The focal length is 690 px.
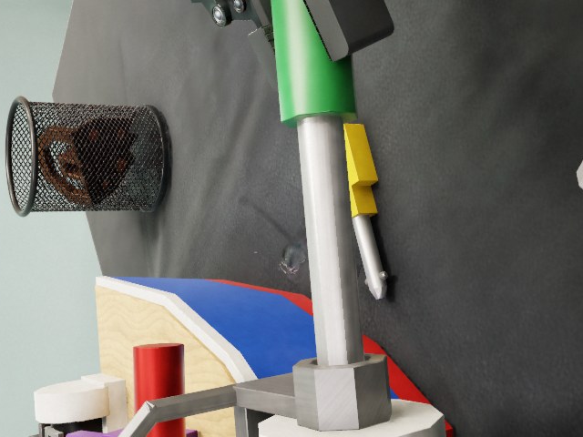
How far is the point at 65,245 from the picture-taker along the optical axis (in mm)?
983

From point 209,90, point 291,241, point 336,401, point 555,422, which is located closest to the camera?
point 336,401

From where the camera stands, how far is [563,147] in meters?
0.24

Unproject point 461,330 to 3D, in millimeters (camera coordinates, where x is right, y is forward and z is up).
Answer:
(69, 281, -46)

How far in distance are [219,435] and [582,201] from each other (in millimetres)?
165

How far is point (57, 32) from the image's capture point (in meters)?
1.28

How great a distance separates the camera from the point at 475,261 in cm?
27.3

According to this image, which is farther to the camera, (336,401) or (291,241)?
(291,241)

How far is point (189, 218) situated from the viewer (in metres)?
0.49

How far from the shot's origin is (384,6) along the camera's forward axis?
7.08 inches

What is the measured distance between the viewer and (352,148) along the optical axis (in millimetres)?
318

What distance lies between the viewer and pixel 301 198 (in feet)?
1.23

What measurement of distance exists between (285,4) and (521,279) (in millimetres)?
139

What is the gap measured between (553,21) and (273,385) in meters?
0.16

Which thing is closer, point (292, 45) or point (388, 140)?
point (292, 45)

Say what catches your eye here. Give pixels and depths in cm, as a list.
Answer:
- spindle [323, 93]: 17.7 cm
- black mesh pen holder [151, 177]: 53.2 cm

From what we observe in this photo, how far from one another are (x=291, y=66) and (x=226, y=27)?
274 millimetres

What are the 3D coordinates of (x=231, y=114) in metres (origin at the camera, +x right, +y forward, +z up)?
(-0.038, 0.437, 0.066)
